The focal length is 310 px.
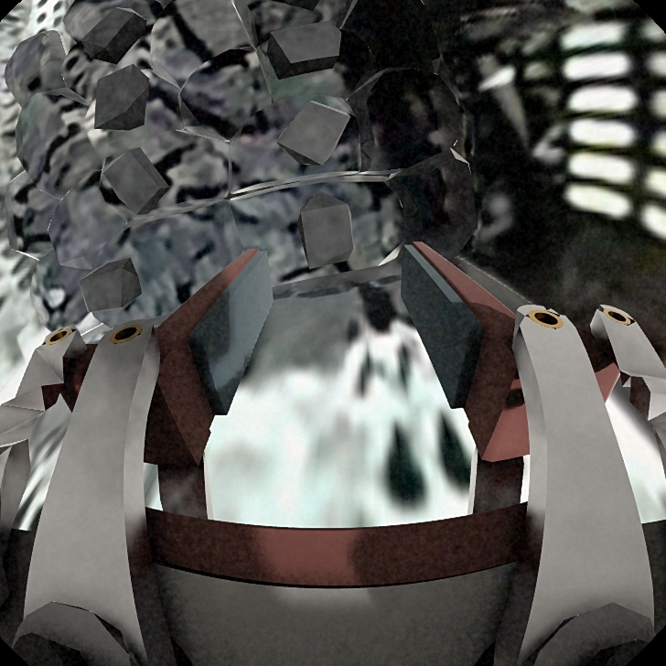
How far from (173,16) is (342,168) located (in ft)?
0.481

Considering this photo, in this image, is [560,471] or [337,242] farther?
[337,242]

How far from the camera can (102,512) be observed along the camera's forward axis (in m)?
0.016

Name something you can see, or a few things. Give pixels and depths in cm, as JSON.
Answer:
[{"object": "big charcoal chunk", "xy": [383, 111], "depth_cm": 14.0}]

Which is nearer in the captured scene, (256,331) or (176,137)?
(256,331)

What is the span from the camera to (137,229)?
145mm

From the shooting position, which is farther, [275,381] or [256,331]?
[275,381]

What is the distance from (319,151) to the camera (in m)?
0.132

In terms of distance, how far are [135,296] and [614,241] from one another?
238 mm

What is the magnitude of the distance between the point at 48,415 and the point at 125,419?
154 millimetres

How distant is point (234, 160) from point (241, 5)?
4.50 inches

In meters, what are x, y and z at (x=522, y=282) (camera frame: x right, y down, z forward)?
(0.105, -0.028, 0.148)

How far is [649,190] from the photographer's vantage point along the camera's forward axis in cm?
5.9

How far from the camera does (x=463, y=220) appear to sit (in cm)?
17.1

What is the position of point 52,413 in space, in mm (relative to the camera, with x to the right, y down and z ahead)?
(-143, 42, 109)

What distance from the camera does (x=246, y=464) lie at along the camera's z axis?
0.082 meters

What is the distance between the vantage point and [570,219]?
0.104 metres

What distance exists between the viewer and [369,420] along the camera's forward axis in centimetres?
9.2
